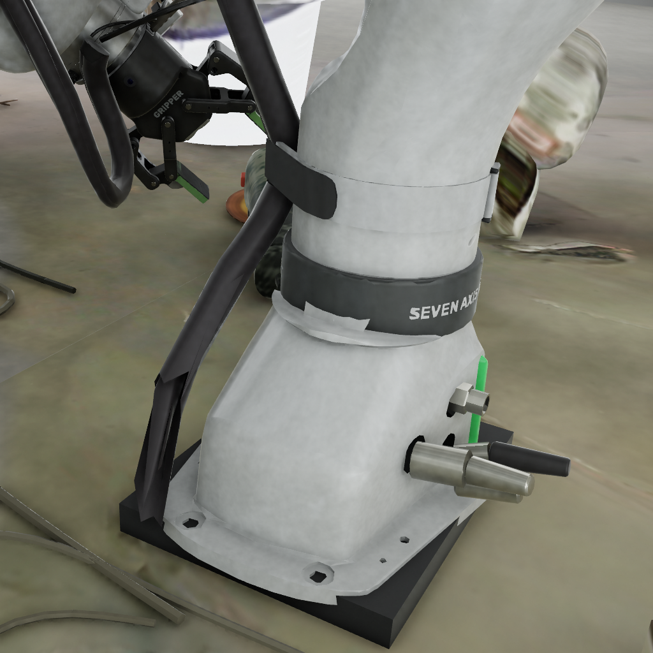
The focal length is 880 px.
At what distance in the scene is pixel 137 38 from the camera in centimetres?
76.7

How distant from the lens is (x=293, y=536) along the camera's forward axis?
46.3cm

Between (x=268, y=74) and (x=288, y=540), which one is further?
(x=268, y=74)

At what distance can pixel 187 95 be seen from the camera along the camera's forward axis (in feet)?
2.66

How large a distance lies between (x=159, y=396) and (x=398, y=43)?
0.23 metres

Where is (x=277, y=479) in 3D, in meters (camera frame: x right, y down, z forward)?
(-0.025, 0.080, 0.458)

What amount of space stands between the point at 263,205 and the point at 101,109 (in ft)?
0.98

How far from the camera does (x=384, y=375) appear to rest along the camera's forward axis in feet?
1.56

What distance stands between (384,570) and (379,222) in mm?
182

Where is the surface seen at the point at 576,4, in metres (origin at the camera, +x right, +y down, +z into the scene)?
(0.107, -0.138, 0.379)

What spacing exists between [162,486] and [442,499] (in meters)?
0.16

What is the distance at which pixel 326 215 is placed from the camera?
0.47 metres

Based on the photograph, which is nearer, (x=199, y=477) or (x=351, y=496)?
(x=351, y=496)

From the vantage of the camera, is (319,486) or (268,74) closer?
(319,486)

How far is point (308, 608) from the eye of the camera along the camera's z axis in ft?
1.51

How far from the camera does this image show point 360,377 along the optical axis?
47.2 centimetres

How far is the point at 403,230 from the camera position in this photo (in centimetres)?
46.2
